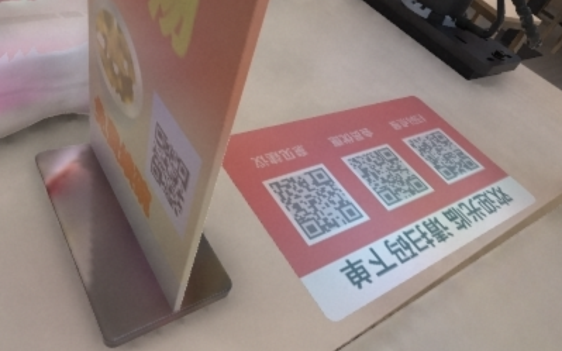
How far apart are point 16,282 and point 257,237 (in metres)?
0.101

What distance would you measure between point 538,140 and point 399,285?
0.234 m

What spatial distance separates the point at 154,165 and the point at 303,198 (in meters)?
0.108

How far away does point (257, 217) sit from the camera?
20.7 centimetres

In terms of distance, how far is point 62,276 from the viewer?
6.19 inches

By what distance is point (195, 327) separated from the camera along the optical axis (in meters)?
0.160

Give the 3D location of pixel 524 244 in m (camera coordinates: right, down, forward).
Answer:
(0.144, 0.041, 0.251)

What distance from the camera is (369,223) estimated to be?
8.96 inches

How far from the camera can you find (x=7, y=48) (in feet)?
0.556

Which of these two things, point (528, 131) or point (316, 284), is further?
point (528, 131)

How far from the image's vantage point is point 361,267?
0.672ft

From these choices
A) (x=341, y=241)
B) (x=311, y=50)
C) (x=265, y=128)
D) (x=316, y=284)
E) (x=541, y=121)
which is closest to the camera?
(x=316, y=284)

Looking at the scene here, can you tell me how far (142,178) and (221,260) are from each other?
58 mm

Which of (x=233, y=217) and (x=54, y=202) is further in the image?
(x=233, y=217)

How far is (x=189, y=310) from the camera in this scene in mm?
159

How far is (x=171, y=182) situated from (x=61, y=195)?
3.05 inches

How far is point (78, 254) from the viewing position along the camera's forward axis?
15.7cm

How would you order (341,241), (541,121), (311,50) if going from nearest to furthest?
(341,241) → (311,50) → (541,121)

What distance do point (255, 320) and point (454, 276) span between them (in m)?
0.110

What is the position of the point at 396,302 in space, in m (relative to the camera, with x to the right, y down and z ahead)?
(0.054, 0.060, 0.197)

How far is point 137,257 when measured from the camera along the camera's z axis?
164 millimetres

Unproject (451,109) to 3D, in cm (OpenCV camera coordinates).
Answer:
(14.1, -5.5, 34.9)

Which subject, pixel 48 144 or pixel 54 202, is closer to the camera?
pixel 54 202
